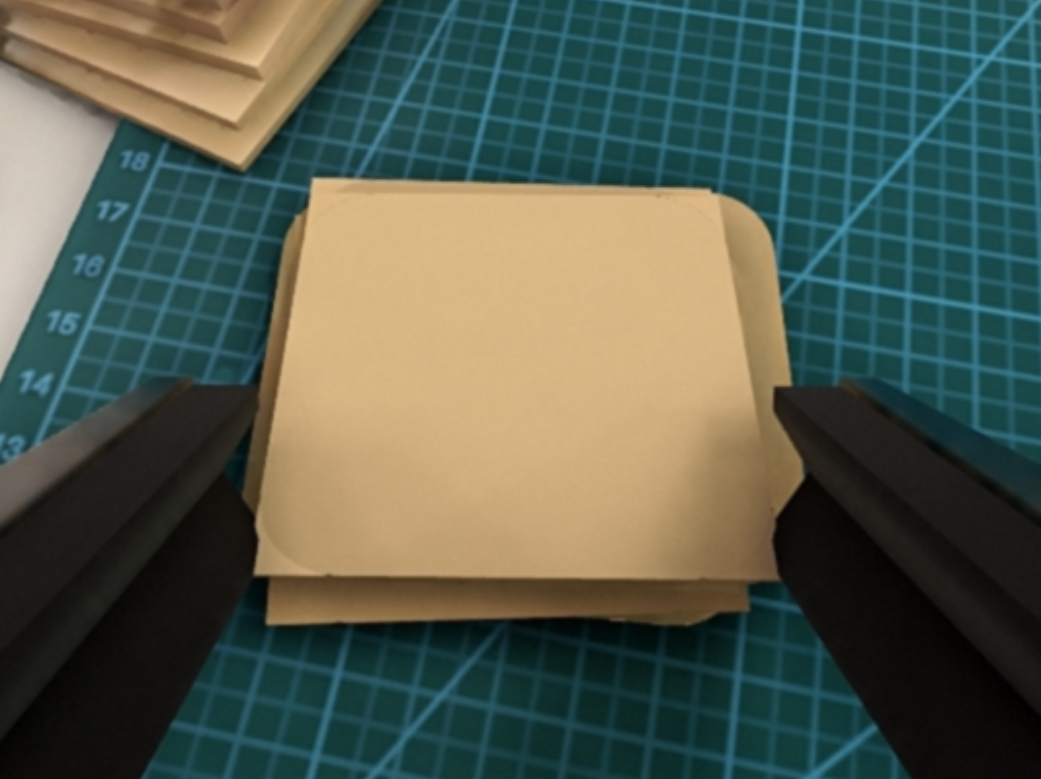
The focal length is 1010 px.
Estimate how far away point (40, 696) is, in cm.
6.8
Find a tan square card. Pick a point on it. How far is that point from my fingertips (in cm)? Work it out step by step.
Where the fingertips would meet: pixel (514, 457), depth ≈ 11.9 cm
Tan square card: pixel (469, 461), depth ≈ 11.9 cm
Ahead = object depth - fingertip depth = 11.9 - 11.9 = 0.0 cm
Right of the fingertips ≈ -0.5 cm
Down from the fingertips ≈ 0.1 cm
Distance = √(ahead² + right² + down²) = √(0.0² + (-0.5)² + 0.1²) = 0.5 cm
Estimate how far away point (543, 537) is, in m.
0.113
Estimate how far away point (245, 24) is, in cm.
16.4
